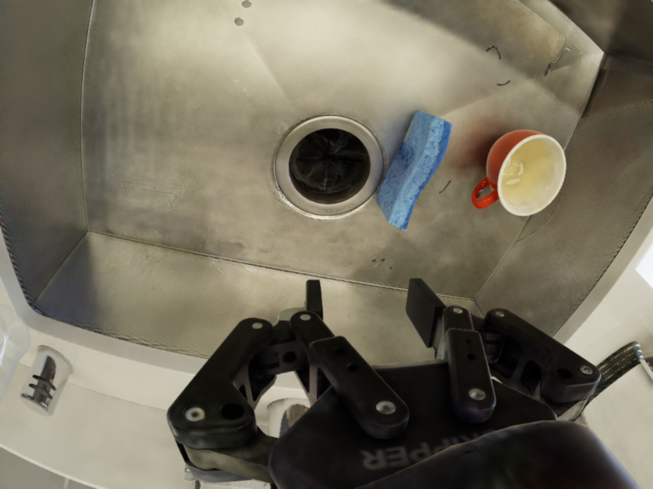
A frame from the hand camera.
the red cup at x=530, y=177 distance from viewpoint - 0.291 m
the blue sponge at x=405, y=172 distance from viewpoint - 0.285 m
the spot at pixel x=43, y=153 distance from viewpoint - 0.203 m
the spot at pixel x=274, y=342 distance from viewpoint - 0.113 m
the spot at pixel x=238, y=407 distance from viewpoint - 0.073 m
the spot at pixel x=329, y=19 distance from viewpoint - 0.241 m
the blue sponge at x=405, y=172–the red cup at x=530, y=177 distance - 0.146 m
